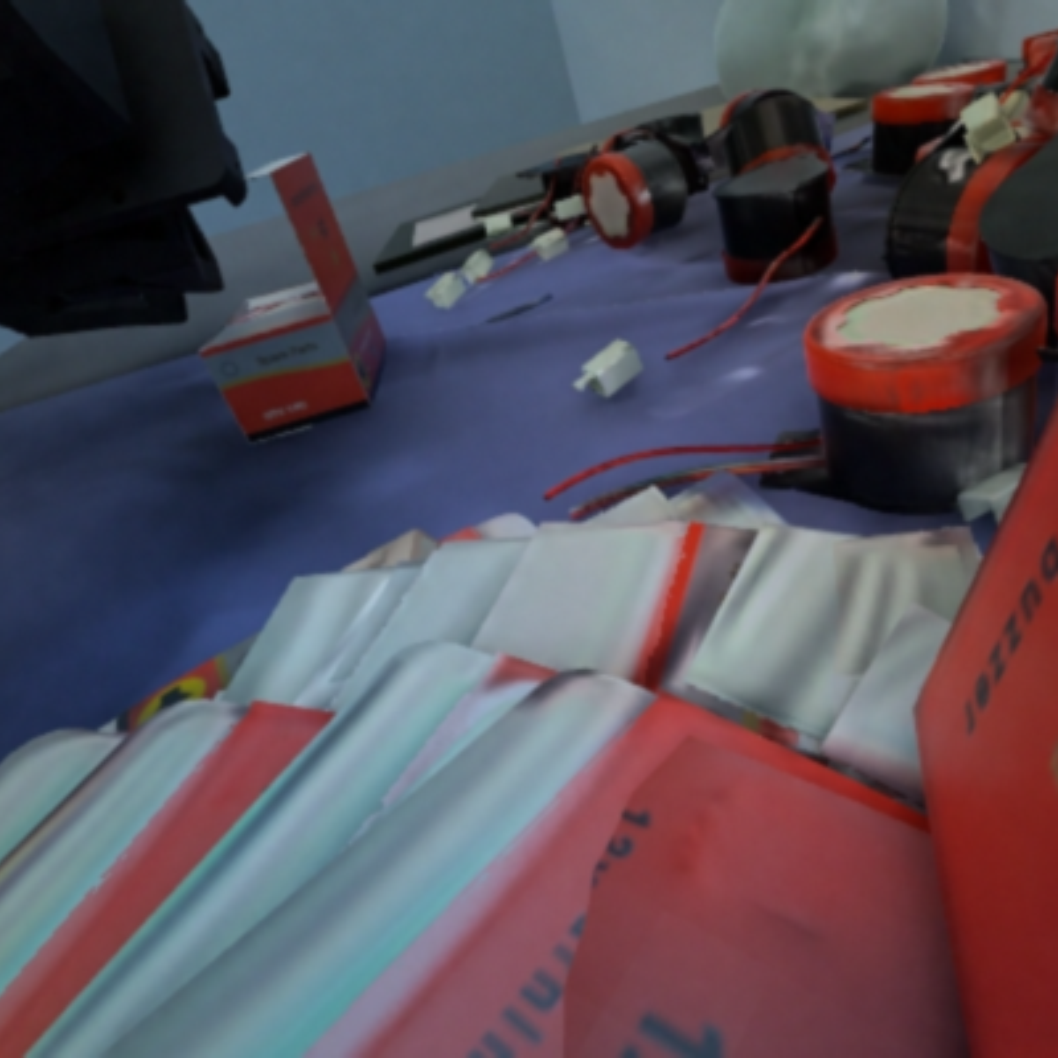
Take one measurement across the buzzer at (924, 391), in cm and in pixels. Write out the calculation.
Physical size ≈ 6.1 cm
Endpoints: (900, 515), (947, 275)
Apparent size = √((947 - 900)² + (515 - 275)²) = 245 px
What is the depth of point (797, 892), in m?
0.070
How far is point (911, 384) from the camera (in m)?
0.159
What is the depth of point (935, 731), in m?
0.076
